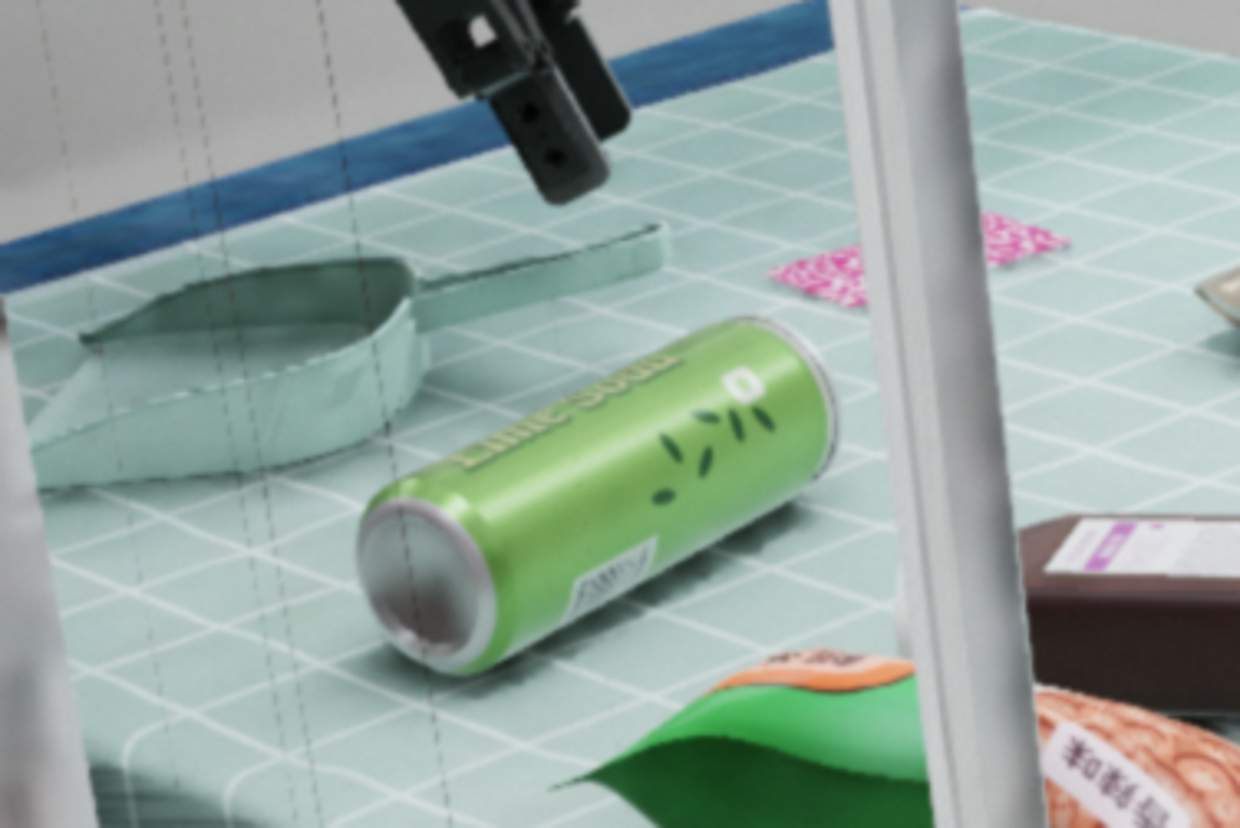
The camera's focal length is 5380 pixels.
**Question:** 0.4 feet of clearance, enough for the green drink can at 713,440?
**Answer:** yes

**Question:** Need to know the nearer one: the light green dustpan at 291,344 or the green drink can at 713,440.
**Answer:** the green drink can

